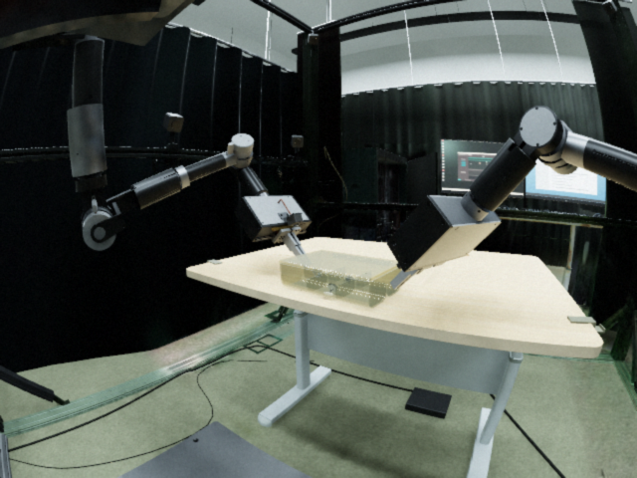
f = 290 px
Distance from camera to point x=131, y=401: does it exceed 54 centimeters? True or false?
true
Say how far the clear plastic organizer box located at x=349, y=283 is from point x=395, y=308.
7.9 centimeters
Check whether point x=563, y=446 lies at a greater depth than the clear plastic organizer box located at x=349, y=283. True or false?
true
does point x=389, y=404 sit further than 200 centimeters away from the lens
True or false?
false
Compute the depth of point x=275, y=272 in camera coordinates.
60.6 centimeters
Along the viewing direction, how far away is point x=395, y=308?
40.2 centimeters
